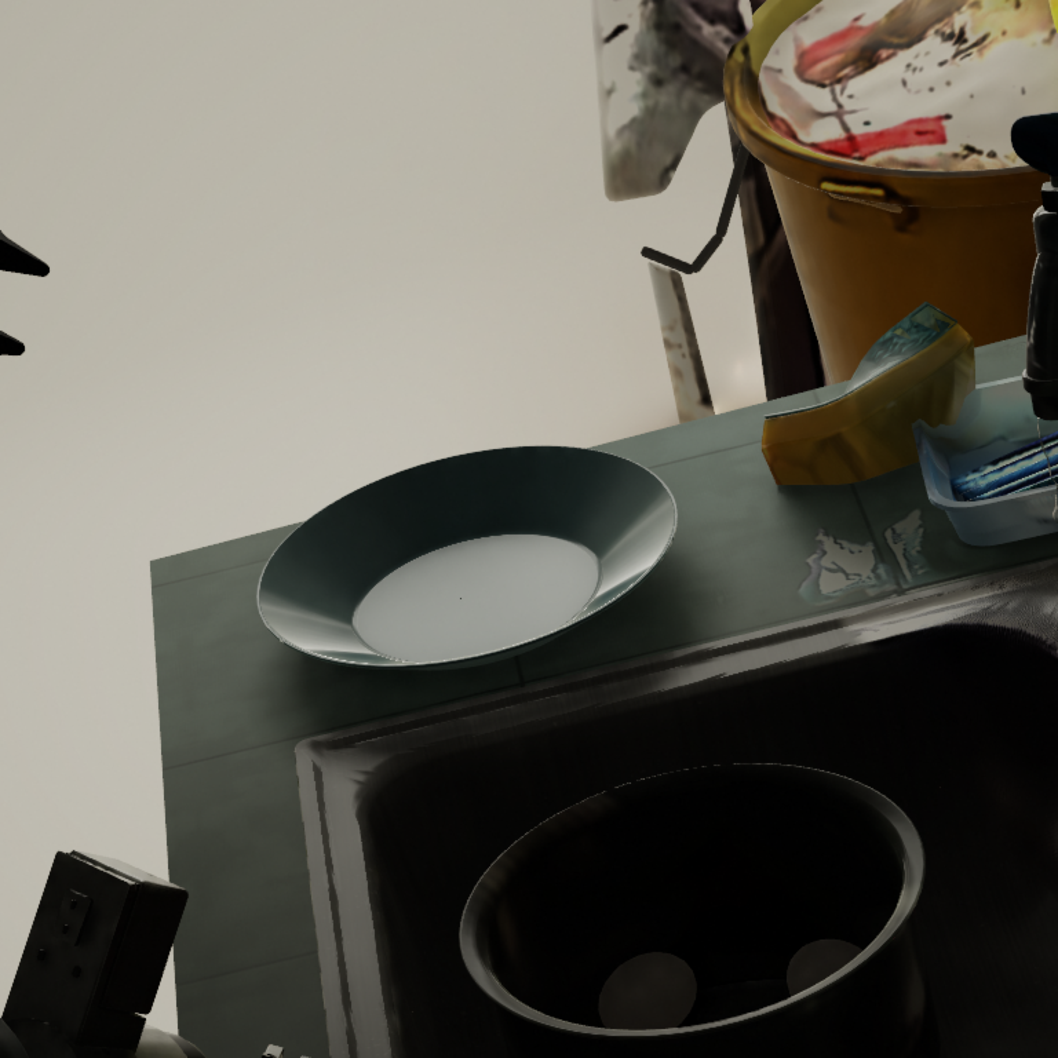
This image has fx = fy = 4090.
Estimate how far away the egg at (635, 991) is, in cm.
208.9
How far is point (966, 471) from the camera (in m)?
2.238
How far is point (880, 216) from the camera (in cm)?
264.1
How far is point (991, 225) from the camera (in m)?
2.602
